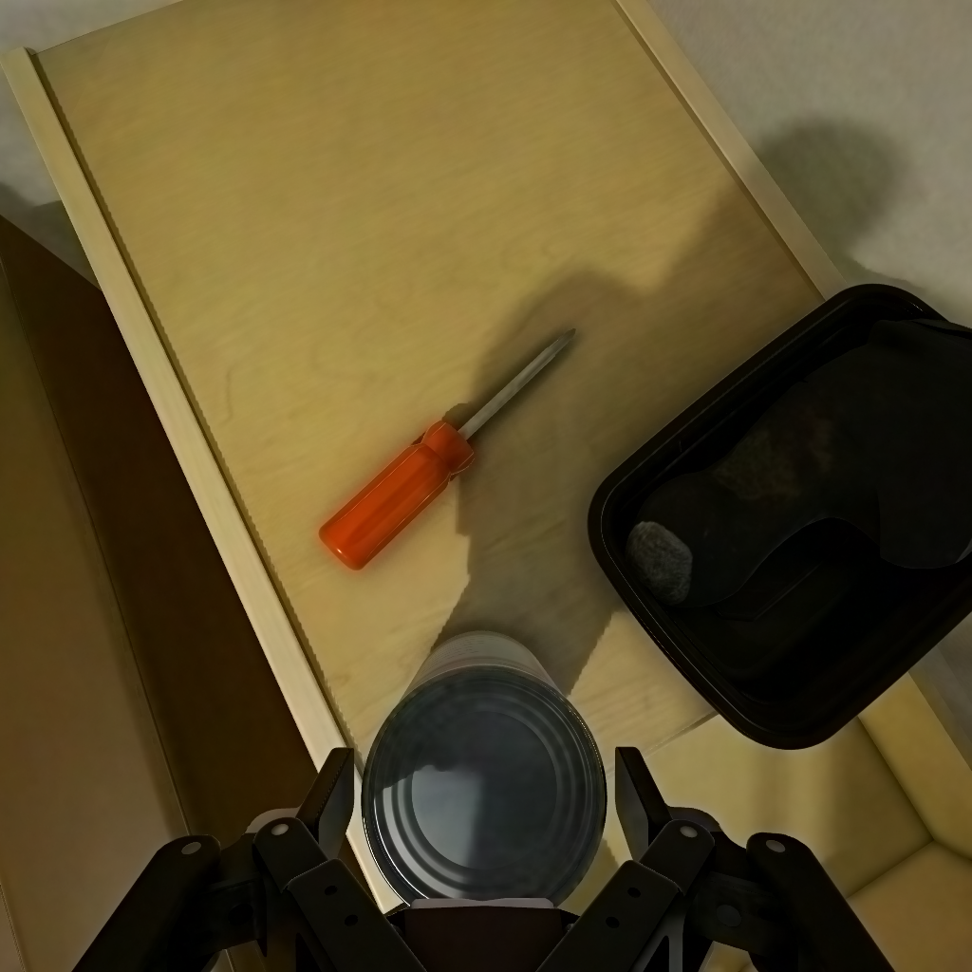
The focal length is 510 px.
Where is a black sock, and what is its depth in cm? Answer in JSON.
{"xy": [818, 453], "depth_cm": 22.7}
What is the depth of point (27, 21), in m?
0.32
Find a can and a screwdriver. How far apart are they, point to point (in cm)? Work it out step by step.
Can: at (453, 797), depth ≈ 15.9 cm
Screwdriver: at (424, 483), depth ≈ 25.6 cm
Gap across the image ≈ 10.1 cm
Depth gap = 25.6 − 15.9 = 9.7 cm
Total distance = √(gap across the image² + depth gap²) = √(10.1² + 9.7²) = 14.0 cm
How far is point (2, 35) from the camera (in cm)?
31.7
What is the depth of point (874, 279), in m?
0.39
